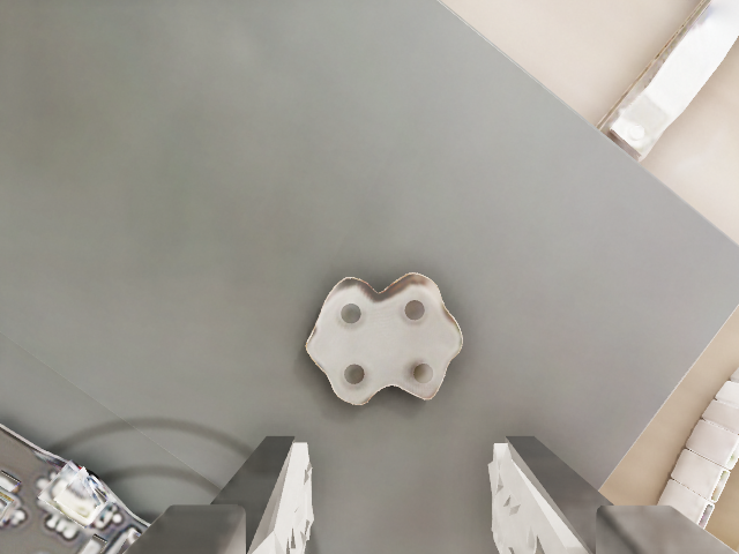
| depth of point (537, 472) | 8 centimeters |
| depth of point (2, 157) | 12 centimeters |
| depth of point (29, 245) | 12 centimeters |
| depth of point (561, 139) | 13 centimeters |
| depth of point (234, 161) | 12 centimeters |
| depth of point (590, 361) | 13 centimeters |
